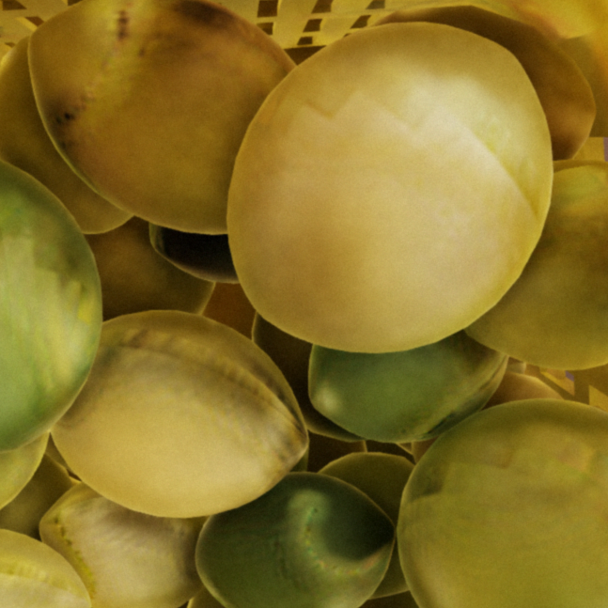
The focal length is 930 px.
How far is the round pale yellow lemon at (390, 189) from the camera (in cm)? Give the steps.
Real size ≈ 5.6 cm
Edges: (344, 350), (438, 23)
Apparent size = √((438 - 344)² + (350 - 23)²) = 340 px
Depth = focal length × real size / apparent size = 930 × 5.6 / 340 = 15.3 cm
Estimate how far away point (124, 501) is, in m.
0.215
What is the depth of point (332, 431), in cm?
24.4
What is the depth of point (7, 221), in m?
0.182
